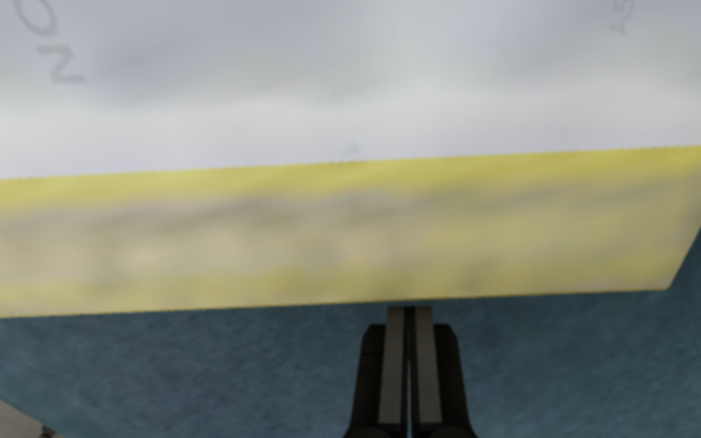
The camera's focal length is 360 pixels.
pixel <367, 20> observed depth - 3 inches
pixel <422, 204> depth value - 4 inches
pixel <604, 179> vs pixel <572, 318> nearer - pixel <604, 179>
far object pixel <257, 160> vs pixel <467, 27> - pixel <257, 160>
